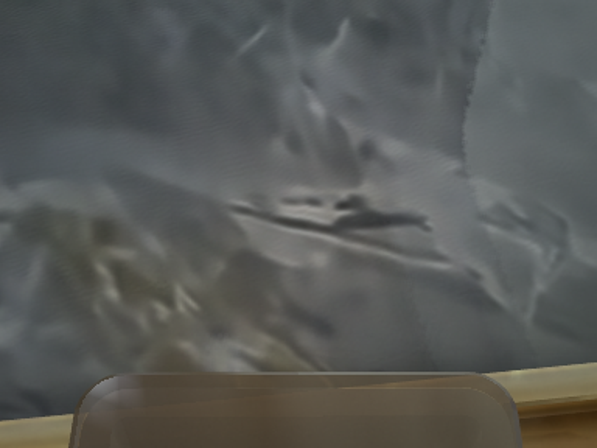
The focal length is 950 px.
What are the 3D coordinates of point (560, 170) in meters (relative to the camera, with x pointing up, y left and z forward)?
(0.017, -0.083, 0.299)

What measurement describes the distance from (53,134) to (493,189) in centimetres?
14.0

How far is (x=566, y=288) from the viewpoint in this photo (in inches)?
10.81

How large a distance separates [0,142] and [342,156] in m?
0.11

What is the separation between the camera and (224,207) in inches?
11.37

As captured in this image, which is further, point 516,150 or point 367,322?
point 516,150

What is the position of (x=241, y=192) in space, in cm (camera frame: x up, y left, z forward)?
(1.0, 1.7, 29.2)

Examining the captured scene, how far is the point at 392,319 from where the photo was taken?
268 mm

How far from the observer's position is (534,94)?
1.038ft

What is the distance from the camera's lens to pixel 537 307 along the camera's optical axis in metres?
0.27

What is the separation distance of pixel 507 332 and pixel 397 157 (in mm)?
67

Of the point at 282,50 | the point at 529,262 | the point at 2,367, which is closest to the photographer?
the point at 2,367

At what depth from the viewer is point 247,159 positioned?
0.981 feet

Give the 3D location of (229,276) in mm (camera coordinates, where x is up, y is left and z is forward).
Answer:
(-15, 20, 275)

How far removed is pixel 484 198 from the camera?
0.29m

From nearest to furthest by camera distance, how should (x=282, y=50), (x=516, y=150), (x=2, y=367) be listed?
(x=2, y=367), (x=516, y=150), (x=282, y=50)

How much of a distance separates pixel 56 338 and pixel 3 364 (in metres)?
0.01

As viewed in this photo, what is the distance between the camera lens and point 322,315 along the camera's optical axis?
0.881 ft

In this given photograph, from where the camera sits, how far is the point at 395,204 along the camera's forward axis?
11.43 inches

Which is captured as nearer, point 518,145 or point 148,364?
point 148,364

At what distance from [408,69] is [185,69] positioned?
2.96 inches

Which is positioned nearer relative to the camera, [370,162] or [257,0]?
[370,162]
